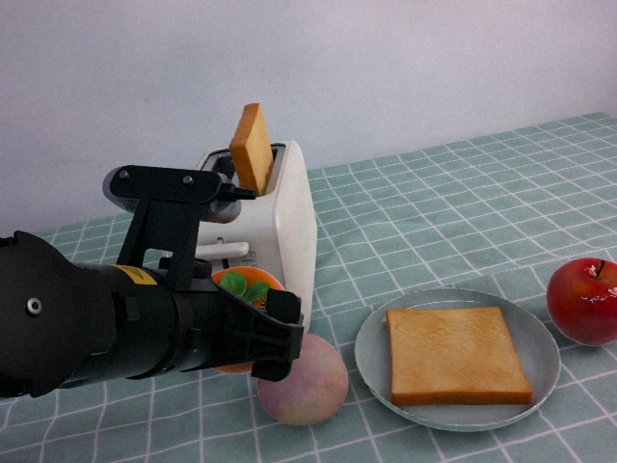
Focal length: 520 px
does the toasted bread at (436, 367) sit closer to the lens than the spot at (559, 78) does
Yes
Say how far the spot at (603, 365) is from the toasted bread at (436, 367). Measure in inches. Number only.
6.0
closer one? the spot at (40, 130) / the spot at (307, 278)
spot at (307, 278)
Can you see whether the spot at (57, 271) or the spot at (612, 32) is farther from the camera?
spot at (612, 32)
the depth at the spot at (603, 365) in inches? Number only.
18.3
